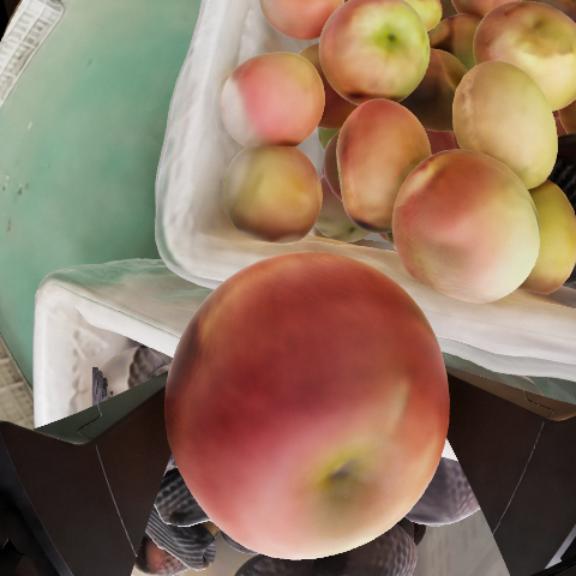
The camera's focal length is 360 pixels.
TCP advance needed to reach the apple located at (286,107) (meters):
0.117
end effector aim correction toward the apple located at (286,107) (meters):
0.001 to the left, 0.114 up
